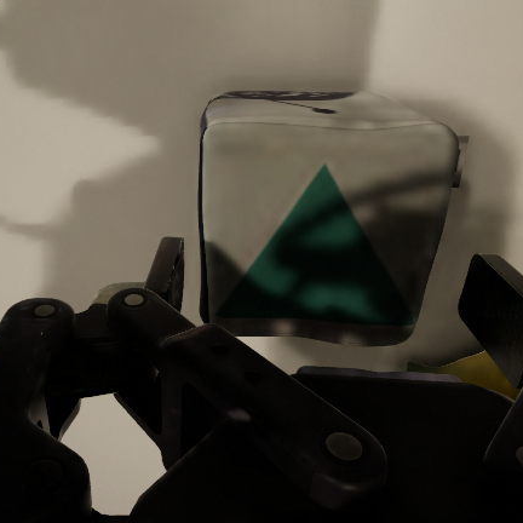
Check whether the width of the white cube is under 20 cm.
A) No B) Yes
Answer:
B
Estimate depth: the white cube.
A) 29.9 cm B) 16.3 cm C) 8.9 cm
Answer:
B
